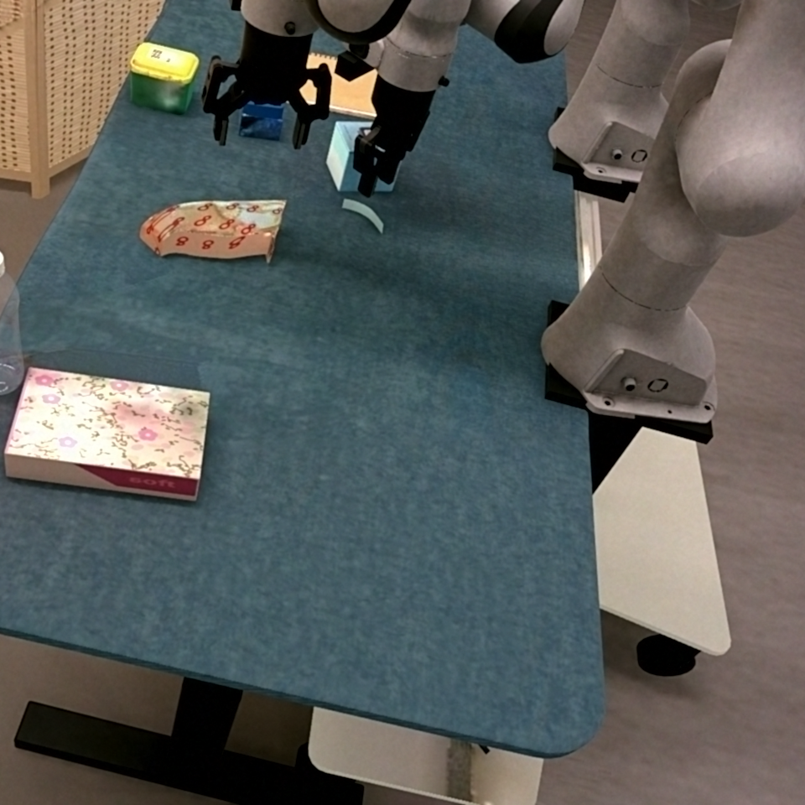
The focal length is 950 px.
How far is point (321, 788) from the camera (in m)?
1.514
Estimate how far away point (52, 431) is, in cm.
95.0
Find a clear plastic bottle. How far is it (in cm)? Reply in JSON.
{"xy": [0, 360], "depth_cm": 97.6}
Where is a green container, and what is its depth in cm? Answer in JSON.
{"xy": [176, 91], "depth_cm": 137.9}
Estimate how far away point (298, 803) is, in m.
1.493
